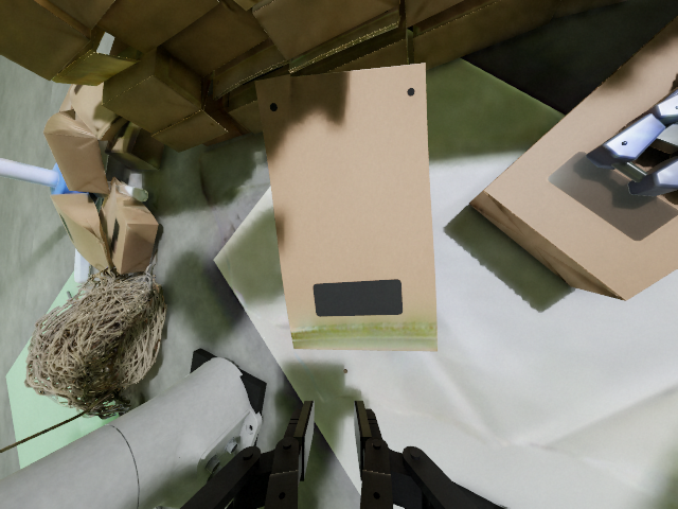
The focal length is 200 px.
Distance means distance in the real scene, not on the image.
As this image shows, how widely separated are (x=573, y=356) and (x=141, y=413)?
50.5 centimetres

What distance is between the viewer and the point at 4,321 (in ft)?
2.754

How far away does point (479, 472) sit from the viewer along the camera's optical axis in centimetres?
22.6

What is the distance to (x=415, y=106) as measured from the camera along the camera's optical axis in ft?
0.508

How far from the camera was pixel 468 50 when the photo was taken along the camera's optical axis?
237 mm

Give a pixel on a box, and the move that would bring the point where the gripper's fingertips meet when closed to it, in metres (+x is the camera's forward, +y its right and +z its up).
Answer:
(131, 234), offset (0.267, -0.427, 0.159)

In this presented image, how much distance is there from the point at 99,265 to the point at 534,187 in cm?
82.7

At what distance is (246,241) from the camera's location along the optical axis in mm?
363

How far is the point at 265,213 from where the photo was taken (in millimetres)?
349

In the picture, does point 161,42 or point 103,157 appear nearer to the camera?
point 161,42

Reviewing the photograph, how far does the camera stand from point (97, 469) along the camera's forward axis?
7.71 inches

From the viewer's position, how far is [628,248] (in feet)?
0.487

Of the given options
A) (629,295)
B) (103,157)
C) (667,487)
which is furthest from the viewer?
(103,157)

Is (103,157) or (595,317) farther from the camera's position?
(103,157)

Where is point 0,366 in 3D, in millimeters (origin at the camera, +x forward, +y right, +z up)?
(841, -1450, -479)

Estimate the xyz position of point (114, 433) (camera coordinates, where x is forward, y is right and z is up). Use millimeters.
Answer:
(224, -256, -204)

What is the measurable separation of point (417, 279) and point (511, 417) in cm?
20.8

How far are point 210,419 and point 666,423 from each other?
498mm
